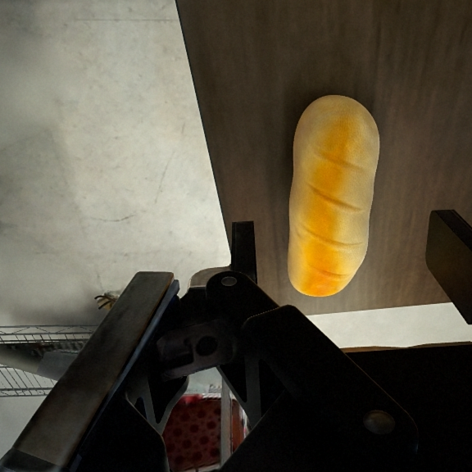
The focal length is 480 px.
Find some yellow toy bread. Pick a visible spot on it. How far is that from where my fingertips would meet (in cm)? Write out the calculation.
Where the fingertips would meet: pixel (338, 234), depth: about 17.2 cm
Yellow toy bread: pixel (348, 154), depth: about 15.7 cm
Forward = object depth - fingertip depth = 15.7 - 17.2 = -1.5 cm
Right of the fingertips: about 0.1 cm
Down from the fingertips: about -2.6 cm
Distance = sqrt(forward^2 + right^2 + down^2) = sqrt((-1.5)^2 + 0.1^2 + (-2.6)^2) = 3.0 cm
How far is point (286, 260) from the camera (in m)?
0.23
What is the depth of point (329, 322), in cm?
155.8
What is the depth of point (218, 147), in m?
0.18
